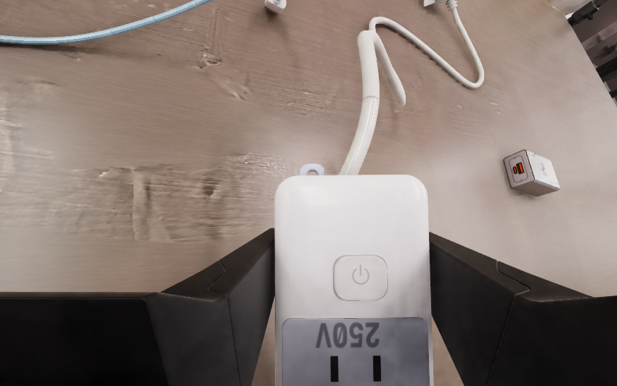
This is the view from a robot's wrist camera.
<question>Could you check if the light blue usb charging cable near column 127, row 29 is closer to the camera than 40 cm?</question>
<answer>yes</answer>
<question>When you look at this picture and think about how far things are from the camera, which would you say is nearer, the power strip cord near column 367, row 53 or pixel column 487, row 363?</question>
<answer>Pixel column 487, row 363 is nearer.</answer>
<question>Quick check: how far is the power strip cord near column 367, row 53 from the light blue usb charging cable near column 127, row 29?</question>
<answer>Around 14.5 cm, point to point.</answer>
<question>What's the camera's distance to the silver charger adapter near column 535, row 178?</question>
<answer>Looks like 30.0 cm.</answer>
<question>How far away does pixel column 83, row 59 sit from the point where this was shot?</question>
<answer>It's 16.5 cm away.</answer>
